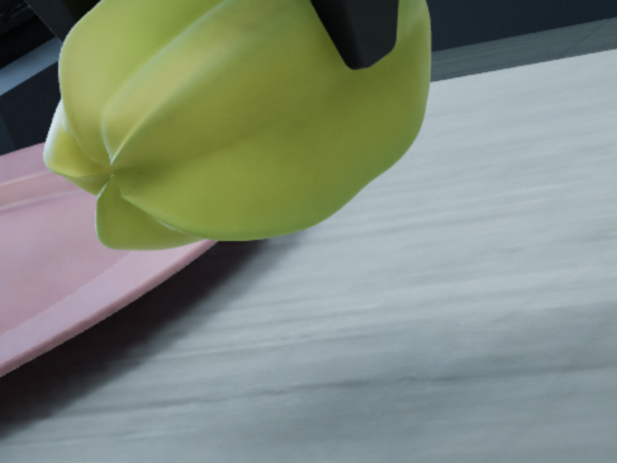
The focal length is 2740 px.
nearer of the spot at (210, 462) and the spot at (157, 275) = the spot at (210, 462)
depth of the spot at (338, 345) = 60cm
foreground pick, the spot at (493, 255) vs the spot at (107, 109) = the spot at (107, 109)
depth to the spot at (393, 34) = 50cm
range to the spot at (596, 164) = 66cm
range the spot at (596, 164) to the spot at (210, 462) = 15cm
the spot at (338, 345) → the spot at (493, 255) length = 4cm
